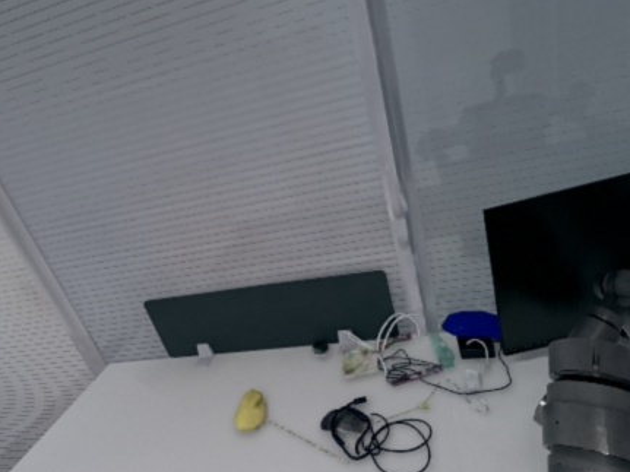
Tell me the distance from the camera to the mottled rectangular box near (357,360). 104.9 cm
Tell me the distance from the camera to the black box near (474,345). 97.2 cm
Tell me the distance from the camera to the spot at pixel (449,330). 100.3 cm
Tell me the distance from the camera to the black tangled cable near (361,401). 93.8 cm
Tell me the distance from the camera to the spot at pixel (249,24). 83.9 cm
Tell me the distance from the camera to the spot at pixel (369,363). 102.7 cm
